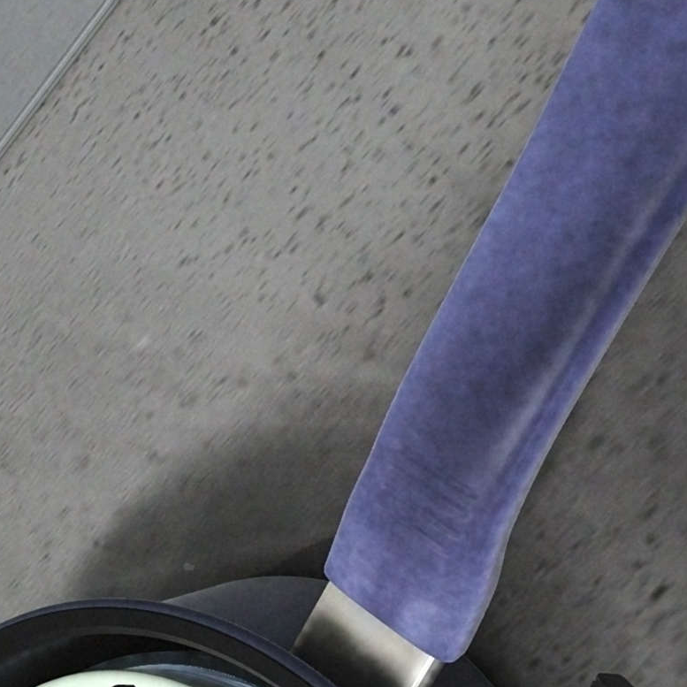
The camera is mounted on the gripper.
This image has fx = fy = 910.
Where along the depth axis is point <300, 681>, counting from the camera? 0.172 m
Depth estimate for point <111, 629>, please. 0.191 m
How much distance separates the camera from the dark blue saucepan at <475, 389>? 0.154 m
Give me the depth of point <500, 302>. 0.153 m
